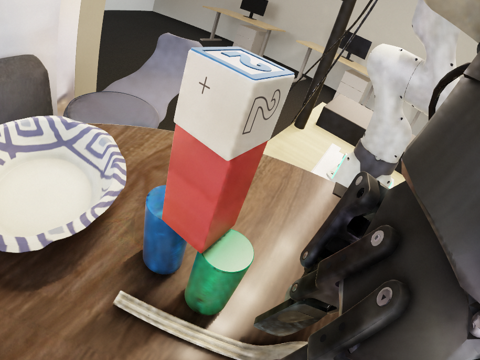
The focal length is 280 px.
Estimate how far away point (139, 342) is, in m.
0.125
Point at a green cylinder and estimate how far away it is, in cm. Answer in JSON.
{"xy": [230, 254], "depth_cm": 13.3}
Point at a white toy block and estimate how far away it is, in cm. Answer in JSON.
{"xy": [246, 105], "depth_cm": 8.4}
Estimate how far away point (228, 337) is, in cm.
14.4
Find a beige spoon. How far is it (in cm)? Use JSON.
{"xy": [226, 348], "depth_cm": 13.4}
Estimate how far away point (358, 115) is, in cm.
113.1
